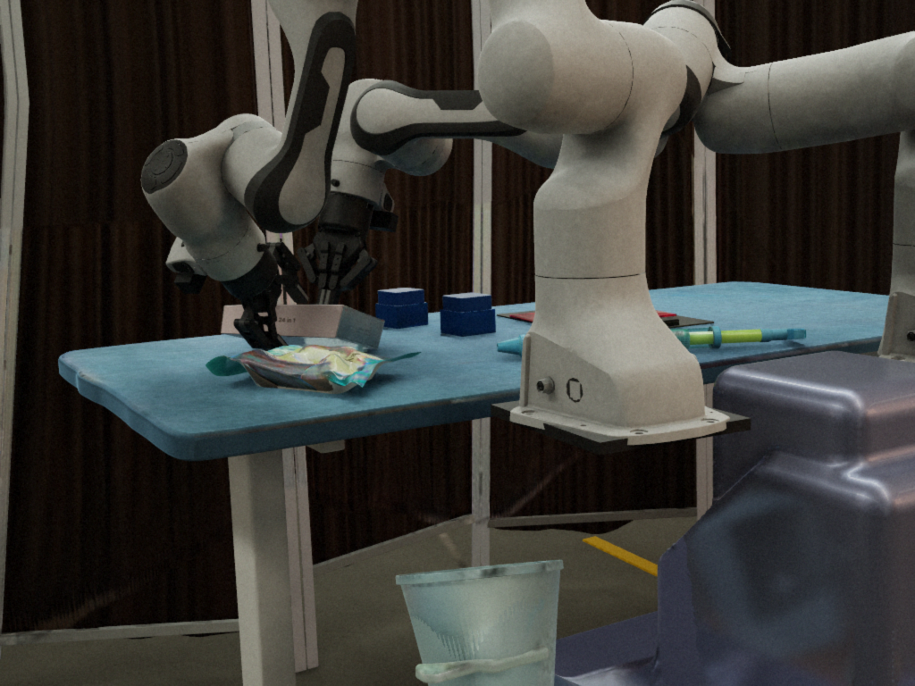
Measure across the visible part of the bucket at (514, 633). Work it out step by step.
True span ≈ 15.7 cm
Opposite edges: (412, 623), (556, 623)
Span in pixels = 556 - 412 = 144 px
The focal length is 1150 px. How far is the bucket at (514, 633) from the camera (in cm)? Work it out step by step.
Distance from the camera = focal length * true span / span in pixels = 1150 * 15.7 / 144 = 125.4 cm
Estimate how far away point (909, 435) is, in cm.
112.9
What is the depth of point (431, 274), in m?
2.405
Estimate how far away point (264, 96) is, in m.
2.145
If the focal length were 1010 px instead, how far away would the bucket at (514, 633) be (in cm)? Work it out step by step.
Distance from the camera = focal length * true span / span in pixels = 1010 * 15.7 / 144 = 110.1 cm
